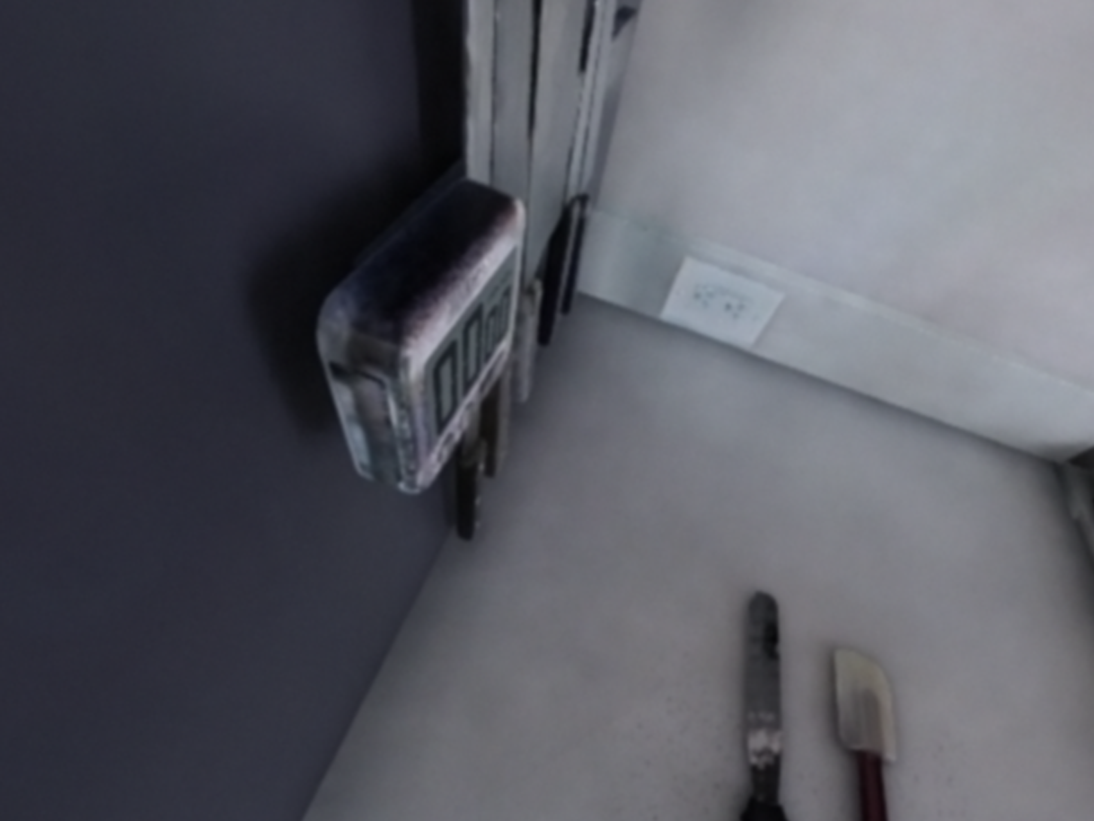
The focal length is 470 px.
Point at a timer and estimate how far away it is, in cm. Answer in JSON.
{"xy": [440, 312], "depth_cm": 10.9}
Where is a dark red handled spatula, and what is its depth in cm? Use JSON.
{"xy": [853, 686], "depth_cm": 37.8}
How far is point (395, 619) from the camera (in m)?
0.32
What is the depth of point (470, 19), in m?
0.12
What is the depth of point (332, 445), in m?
0.16
